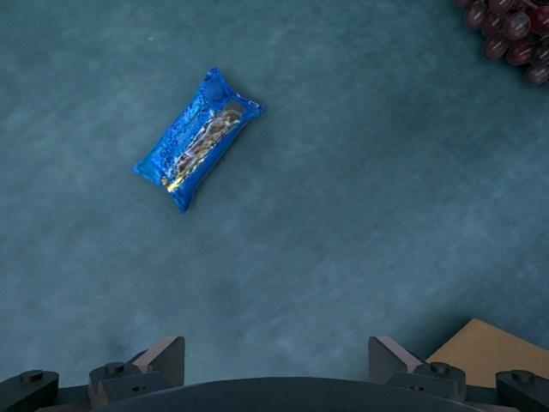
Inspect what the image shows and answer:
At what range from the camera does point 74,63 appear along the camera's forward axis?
14.27 inches

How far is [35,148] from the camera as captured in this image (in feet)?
1.17

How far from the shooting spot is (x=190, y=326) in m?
0.32

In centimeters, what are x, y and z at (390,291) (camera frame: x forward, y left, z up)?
(31.1, -9.9, -7.2)

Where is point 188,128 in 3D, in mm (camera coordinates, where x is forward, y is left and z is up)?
(305, 72, 64)

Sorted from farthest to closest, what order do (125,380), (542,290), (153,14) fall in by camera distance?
(153,14)
(542,290)
(125,380)

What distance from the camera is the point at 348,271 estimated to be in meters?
0.32

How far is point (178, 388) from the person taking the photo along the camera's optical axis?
22mm

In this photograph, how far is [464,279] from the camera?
307 millimetres

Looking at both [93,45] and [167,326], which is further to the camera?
[93,45]

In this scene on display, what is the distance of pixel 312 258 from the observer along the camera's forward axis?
12.61 inches

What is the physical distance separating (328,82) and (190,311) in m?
0.24

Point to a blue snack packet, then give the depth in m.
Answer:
[194,135], 0.303 m

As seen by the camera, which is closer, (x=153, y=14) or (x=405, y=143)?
(x=405, y=143)

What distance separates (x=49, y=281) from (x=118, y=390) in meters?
0.33

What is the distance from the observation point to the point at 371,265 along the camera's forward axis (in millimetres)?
315

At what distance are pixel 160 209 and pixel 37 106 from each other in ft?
0.54

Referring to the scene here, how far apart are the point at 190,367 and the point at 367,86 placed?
0.968ft
